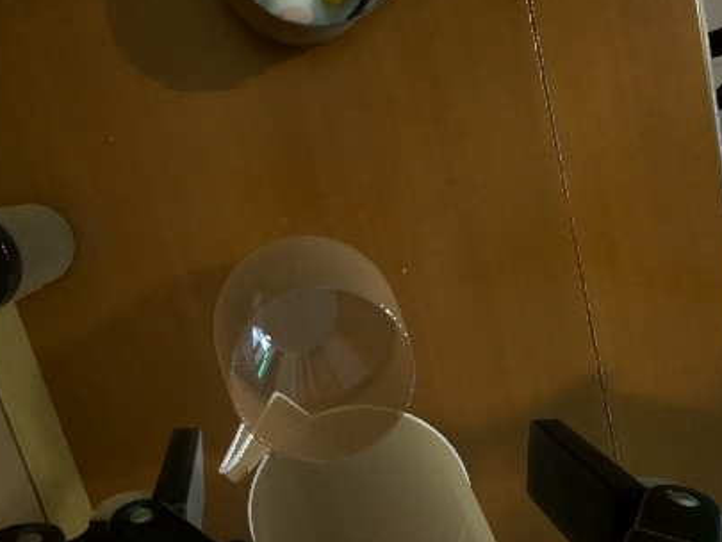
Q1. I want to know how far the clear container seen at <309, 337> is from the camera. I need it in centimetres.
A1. About 31.6 centimetres.

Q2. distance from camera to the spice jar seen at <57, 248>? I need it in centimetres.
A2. About 26.4 centimetres.

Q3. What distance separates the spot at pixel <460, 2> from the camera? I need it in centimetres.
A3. About 31.0 centimetres.

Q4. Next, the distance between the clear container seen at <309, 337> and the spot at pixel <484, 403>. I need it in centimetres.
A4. About 10.9 centimetres.

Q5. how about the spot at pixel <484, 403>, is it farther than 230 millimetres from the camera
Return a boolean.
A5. True

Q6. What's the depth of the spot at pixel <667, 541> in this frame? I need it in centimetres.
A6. About 9.7 centimetres.

